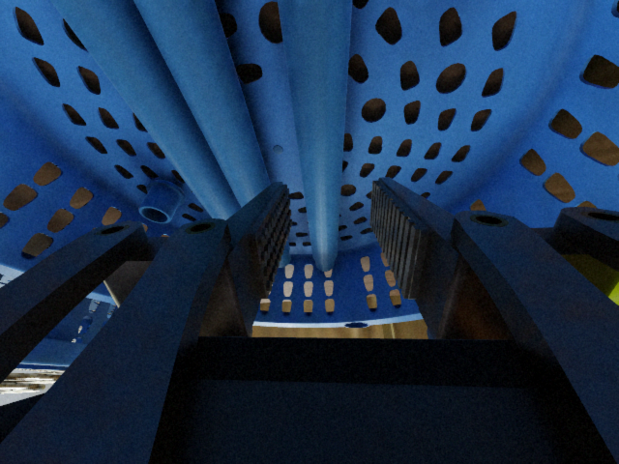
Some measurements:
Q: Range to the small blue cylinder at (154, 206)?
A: ~0.128 m.
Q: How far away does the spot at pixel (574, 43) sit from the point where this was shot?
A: ~0.078 m.
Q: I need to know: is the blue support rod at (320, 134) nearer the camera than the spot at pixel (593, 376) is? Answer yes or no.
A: No.
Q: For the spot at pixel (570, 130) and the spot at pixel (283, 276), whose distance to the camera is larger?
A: The spot at pixel (283, 276).
